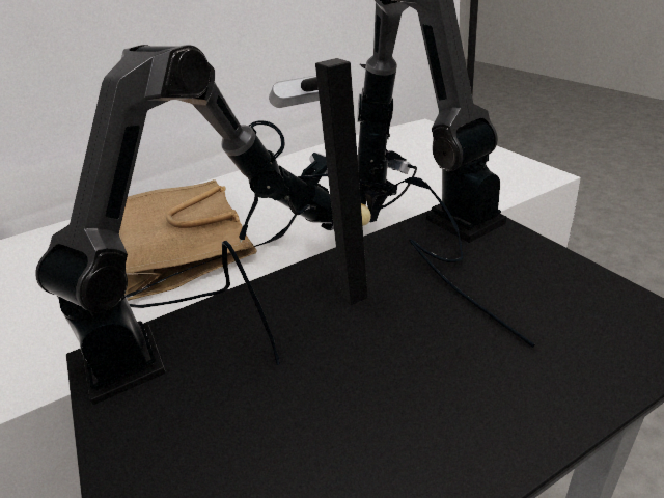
Measure the spot at pixel column 369, row 486 to the spot at pixel column 88, row 454, straight line. Give it in millimetres. -> Roughly 315 millimetres
From this vantage point, how far off is the spot at pixel column 136, row 378? Give it in millimetres. -> Roughly 610 millimetres
How far apart, point to point, are the spot at pixel column 168, row 60 and the spot at pixel column 431, row 272? Give it in millimetres. -> Roughly 471 millimetres
Based on this photo, what's the distance between the spot at pixel column 136, row 378 and the spot at pixel column 346, row 276? Give it in millimetres. -> Roughly 305 millimetres
